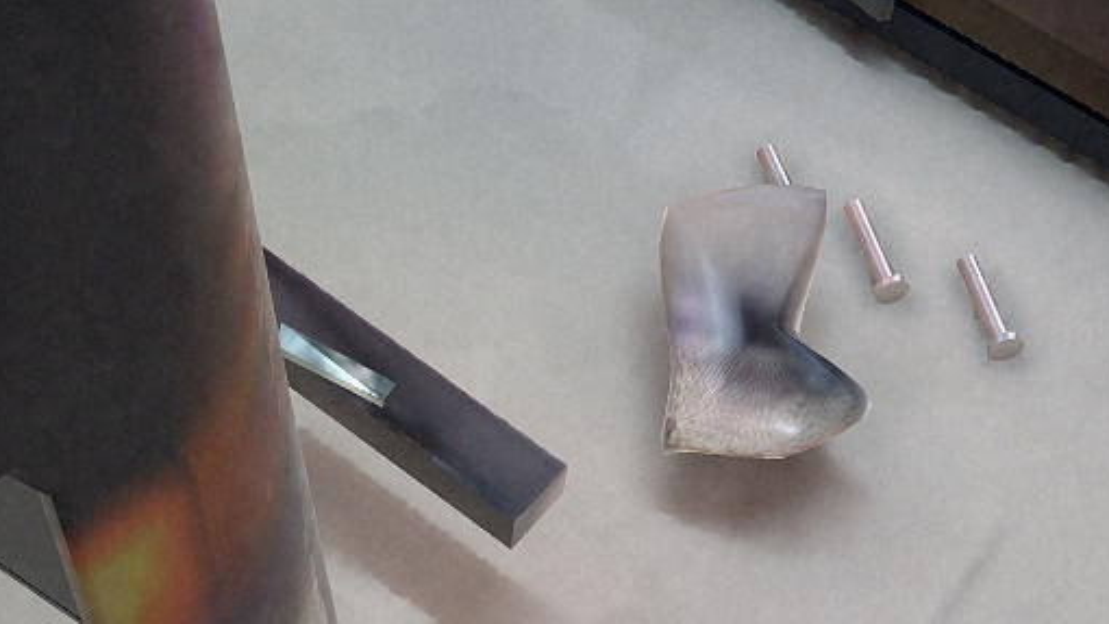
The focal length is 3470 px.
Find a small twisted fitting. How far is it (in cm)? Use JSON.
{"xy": [712, 318], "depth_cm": 85.2}
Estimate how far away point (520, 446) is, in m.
0.796
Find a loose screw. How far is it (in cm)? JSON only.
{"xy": [999, 351], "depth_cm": 90.7}
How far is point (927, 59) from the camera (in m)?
0.955
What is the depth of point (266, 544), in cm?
51.6
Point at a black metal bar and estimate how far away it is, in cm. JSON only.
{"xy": [403, 416], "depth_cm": 79.9}
